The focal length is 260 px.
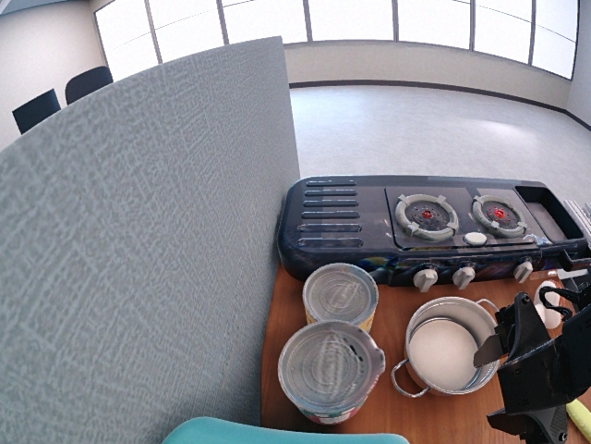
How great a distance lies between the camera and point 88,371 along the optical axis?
0.059m

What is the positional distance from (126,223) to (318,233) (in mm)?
227

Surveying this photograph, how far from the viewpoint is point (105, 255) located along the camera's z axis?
76mm

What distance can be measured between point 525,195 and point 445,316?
0.289 metres

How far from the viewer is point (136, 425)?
7.3cm

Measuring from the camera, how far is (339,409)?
126mm

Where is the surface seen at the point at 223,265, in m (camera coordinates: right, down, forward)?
(-0.051, 0.030, 0.178)

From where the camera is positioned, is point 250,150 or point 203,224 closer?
point 203,224

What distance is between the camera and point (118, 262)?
3.25 inches

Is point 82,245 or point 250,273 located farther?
point 250,273

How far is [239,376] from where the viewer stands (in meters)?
0.193

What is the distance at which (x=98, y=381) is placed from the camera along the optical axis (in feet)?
0.202

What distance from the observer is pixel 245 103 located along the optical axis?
21.8 centimetres

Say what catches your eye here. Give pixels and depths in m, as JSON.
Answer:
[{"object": "black toy stove", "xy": [377, 221], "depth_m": 0.298}, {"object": "silver metal bowl", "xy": [435, 326], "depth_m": 0.231}]

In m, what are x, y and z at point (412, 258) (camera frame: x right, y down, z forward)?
(0.121, 0.038, 0.252)

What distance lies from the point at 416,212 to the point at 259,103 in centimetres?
22.1

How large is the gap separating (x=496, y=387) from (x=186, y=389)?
0.269 metres

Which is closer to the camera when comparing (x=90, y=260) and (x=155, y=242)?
(x=90, y=260)
